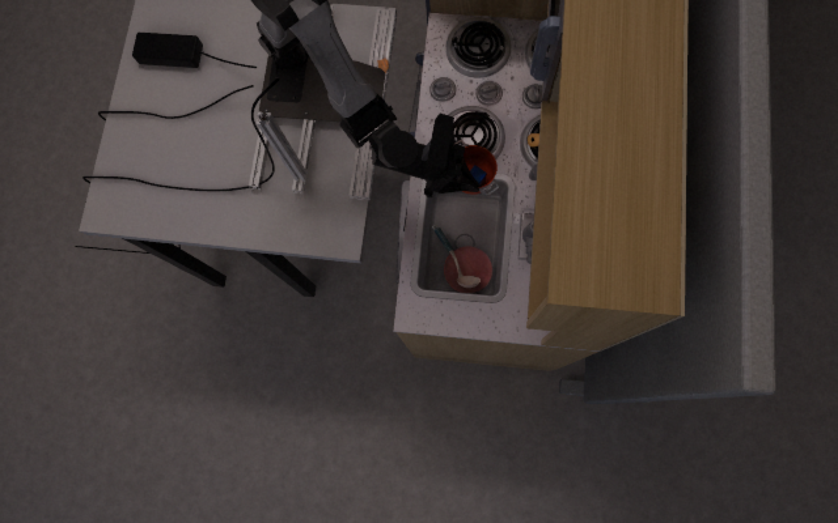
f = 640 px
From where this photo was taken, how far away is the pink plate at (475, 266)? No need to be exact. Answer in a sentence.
It's 1.3 m away.
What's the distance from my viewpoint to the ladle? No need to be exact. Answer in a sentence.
It's about 1.3 m away.
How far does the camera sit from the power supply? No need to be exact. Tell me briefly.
Roughly 1.3 m from the viewpoint.
